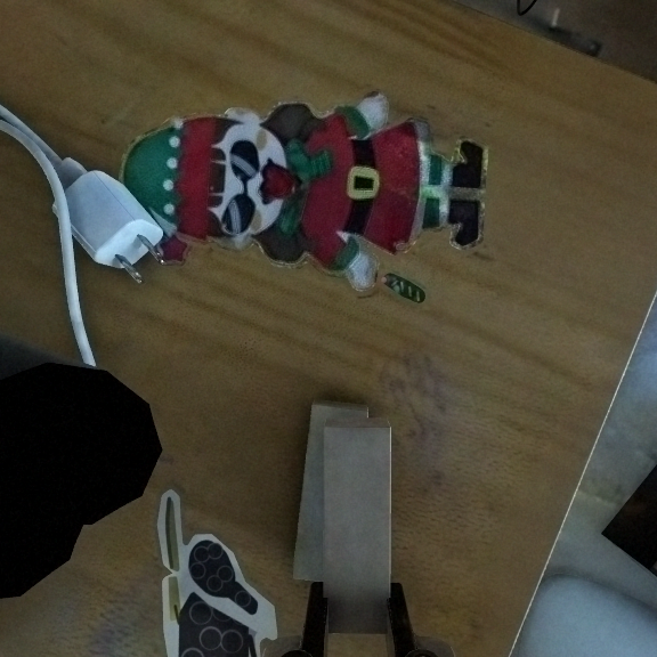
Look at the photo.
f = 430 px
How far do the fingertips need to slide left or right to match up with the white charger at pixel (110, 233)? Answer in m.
0.098 metres to the left
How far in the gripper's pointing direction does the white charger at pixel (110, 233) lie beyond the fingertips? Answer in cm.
0.5 centimetres
